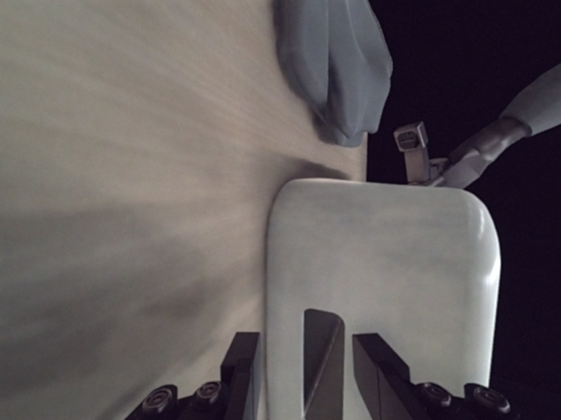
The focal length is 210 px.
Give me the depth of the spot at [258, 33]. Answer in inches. 3.9 in
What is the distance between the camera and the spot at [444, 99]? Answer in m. 1.267 m
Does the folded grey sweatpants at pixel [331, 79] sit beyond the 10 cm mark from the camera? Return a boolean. true
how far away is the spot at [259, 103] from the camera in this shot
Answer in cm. 10.1 cm
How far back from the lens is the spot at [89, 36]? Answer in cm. 4.4 cm
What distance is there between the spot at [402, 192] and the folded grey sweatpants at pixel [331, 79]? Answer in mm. 97 mm
